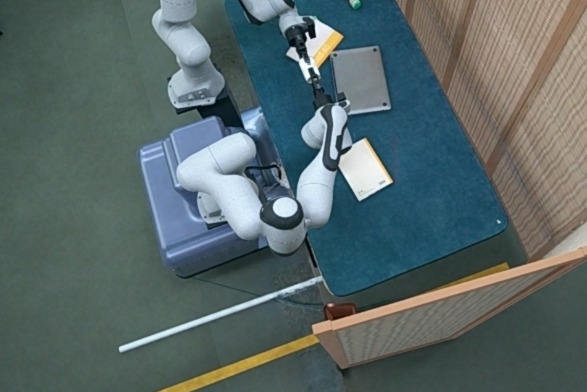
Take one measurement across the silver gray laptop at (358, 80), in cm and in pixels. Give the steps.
Actual size ≈ 21.0 cm
Endpoints: (333, 84), (385, 77)
Apparent size = sqrt((385 - 333)^2 + (84 - 77)^2) = 52 px
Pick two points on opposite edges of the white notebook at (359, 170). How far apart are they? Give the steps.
Actual size ≈ 14.5 cm
Endpoints: (346, 179), (378, 159)
Apparent size = sqrt((378 - 346)^2 + (179 - 159)^2) = 38 px
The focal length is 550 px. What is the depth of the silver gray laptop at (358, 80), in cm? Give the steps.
Distance from the camera = focal length * actual size / apparent size = 550 * 21.0 / 52 = 222.1 cm
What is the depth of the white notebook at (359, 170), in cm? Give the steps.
Distance from the camera = focal length * actual size / apparent size = 550 * 14.5 / 38 = 209.9 cm
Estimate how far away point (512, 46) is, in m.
2.087
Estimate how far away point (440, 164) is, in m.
2.098
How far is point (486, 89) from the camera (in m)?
2.464
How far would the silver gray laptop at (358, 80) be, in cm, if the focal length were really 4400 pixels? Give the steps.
Distance from the camera = focal length * actual size / apparent size = 4400 * 21.0 / 52 = 1776.9 cm
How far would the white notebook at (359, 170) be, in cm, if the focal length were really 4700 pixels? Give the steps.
Distance from the camera = focal length * actual size / apparent size = 4700 * 14.5 / 38 = 1793.4 cm
